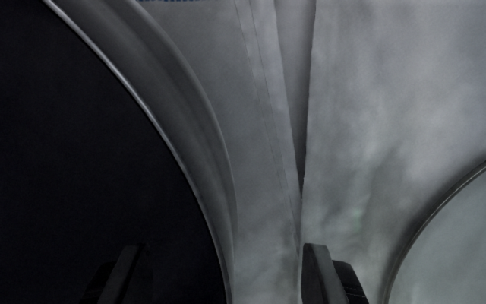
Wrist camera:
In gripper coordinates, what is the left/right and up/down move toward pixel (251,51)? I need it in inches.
It's 0.4 in right and 2.3 in up in the gripper's frame.
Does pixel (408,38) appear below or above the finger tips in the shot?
Pixel (408,38) appears above the finger tips in the shot.
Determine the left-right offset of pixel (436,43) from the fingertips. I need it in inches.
Around 3.8 in right.
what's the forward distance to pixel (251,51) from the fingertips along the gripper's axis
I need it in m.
Pixel (251,51): 0.085 m.
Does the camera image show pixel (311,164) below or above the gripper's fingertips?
Pixel (311,164) appears above the gripper's fingertips in the camera image.
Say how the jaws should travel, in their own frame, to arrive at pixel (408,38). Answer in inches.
The TCP reaches pixel (408,38) after a tool-frame translation of 3.3 in right, 2.5 in up and 3.3 in forward.
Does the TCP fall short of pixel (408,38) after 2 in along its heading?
yes
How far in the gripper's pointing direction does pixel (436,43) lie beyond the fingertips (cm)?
It's 8.3 cm.
